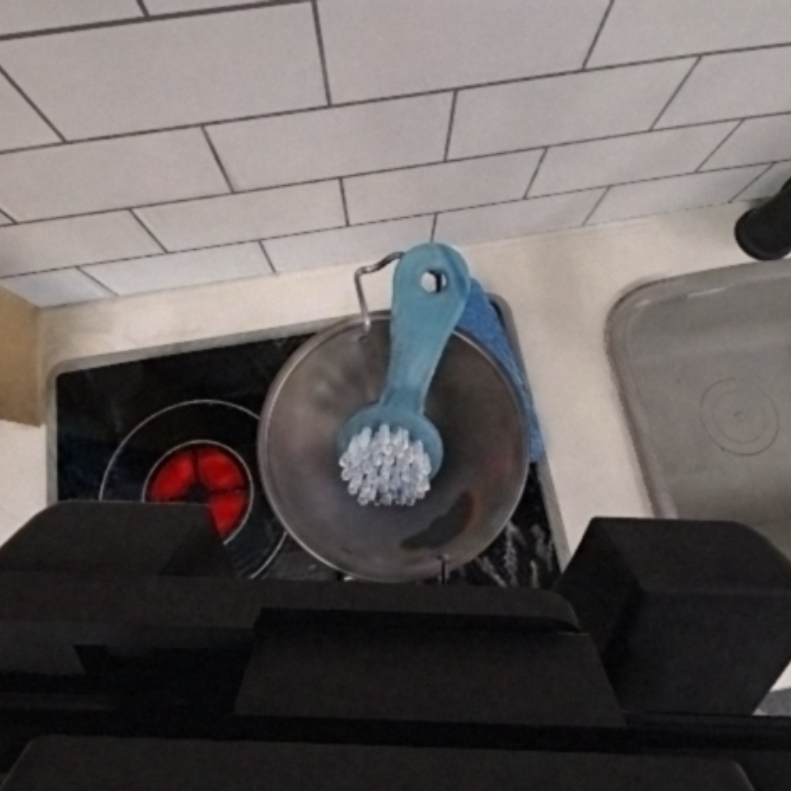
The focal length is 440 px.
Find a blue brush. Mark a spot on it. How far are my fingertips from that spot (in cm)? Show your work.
Where the fingertips would meet: pixel (388, 584), depth ≈ 15.5 cm
Blue brush: pixel (410, 447), depth ≈ 15.8 cm
Ahead = object depth - fingertip depth = 15.8 - 15.5 = 0.3 cm
Right of the fingertips ≈ 0.8 cm
Down from the fingertips ≈ -4.8 cm
Distance = √(ahead² + right² + down²) = √(0.3² + 0.8² + (-4.8)²) = 4.9 cm
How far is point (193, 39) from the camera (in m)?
0.14
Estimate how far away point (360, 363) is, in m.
0.18
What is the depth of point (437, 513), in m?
0.17
